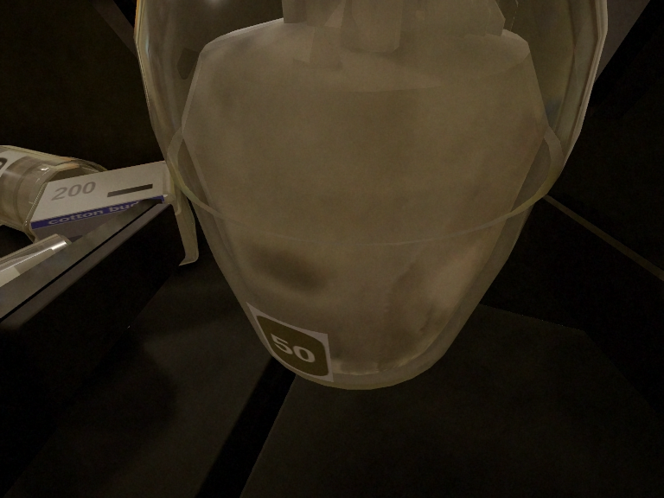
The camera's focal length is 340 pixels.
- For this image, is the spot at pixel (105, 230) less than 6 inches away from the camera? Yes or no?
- yes
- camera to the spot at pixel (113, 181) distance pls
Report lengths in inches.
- The depth is 8.2 inches.
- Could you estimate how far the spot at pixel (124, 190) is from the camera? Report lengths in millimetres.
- Depth: 200 millimetres.
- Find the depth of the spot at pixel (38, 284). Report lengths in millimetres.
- I'd estimate 49 millimetres.
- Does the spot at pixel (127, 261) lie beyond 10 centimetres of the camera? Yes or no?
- no
